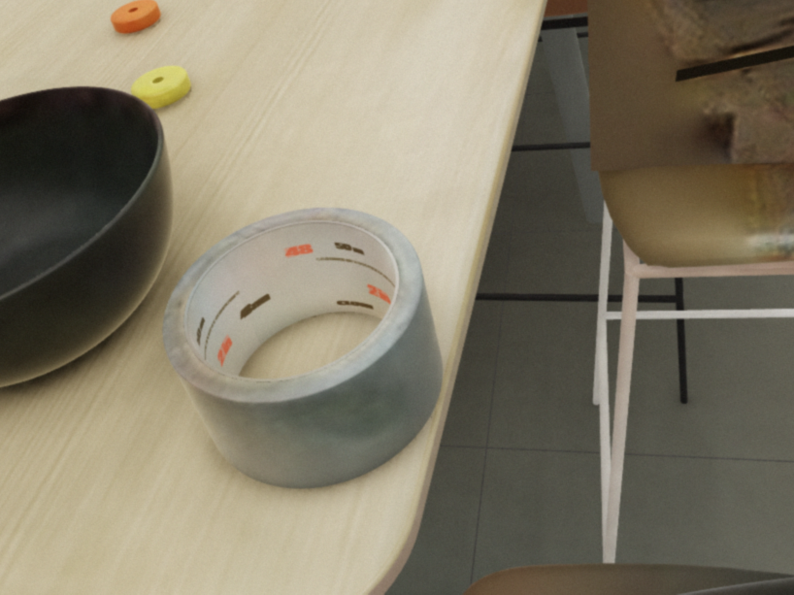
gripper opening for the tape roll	8.5cm
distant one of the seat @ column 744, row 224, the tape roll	the seat
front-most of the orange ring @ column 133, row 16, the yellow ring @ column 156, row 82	the yellow ring
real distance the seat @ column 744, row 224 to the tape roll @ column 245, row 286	51.5cm
